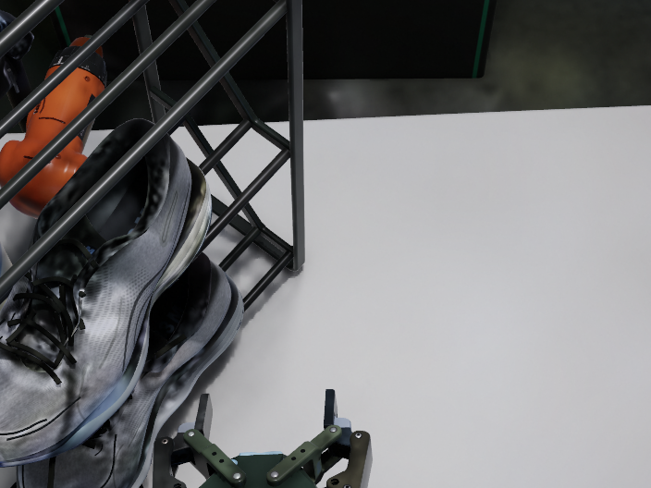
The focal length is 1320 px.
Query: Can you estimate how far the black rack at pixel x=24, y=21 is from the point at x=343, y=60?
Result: 1.71 m.
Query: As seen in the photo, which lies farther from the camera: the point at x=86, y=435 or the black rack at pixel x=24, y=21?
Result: The point at x=86, y=435.
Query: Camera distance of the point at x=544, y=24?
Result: 2.47 m.
